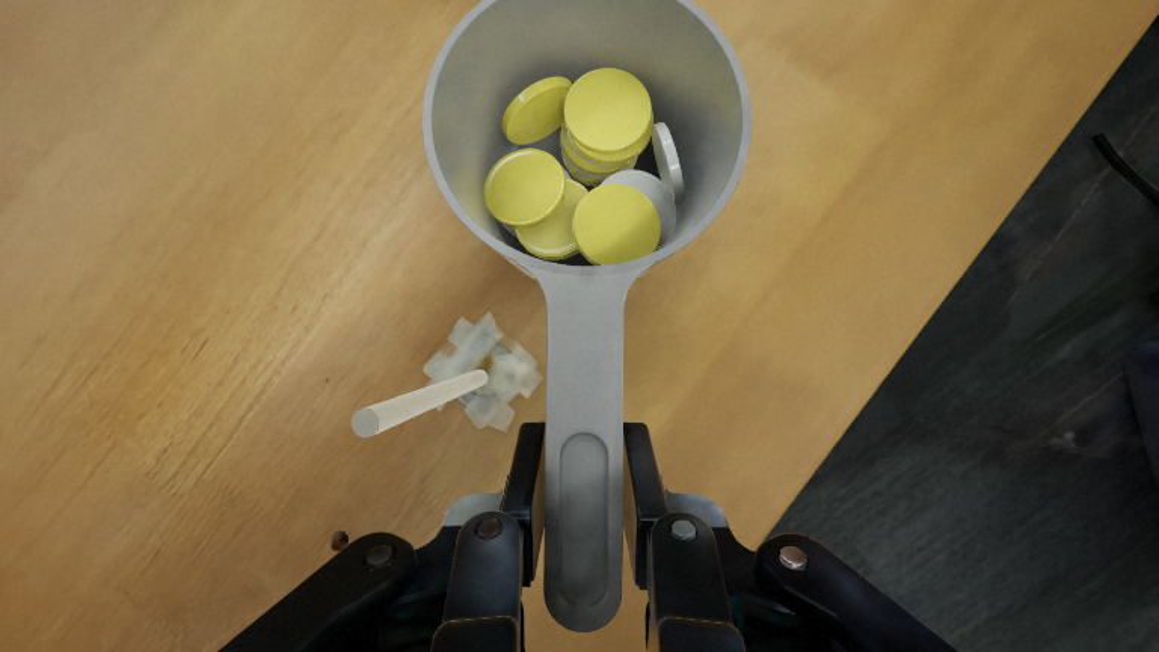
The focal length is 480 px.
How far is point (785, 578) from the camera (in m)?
0.081
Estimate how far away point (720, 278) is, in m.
0.220
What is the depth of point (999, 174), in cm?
22.0
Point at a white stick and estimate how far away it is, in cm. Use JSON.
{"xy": [385, 412], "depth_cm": 12.7}
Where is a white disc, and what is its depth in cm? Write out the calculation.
Pixel: (673, 172)
Opposite edges: (658, 123), (679, 207)
Apparent span = sqrt((679 - 658)**2 + (207 - 123)**2) = 87 px
True span ~ 2.8 cm
Distance = focal length * true span / apparent span = 480 * 2.8 / 87 = 15.4 cm
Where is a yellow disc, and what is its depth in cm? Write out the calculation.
Pixel: (611, 106)
Opposite edges: (564, 111), (651, 111)
Apparent span = 651 - 564 = 87 px
True span ~ 2.9 cm
Distance = focal length * true span / apparent span = 480 * 2.9 / 87 = 16.0 cm
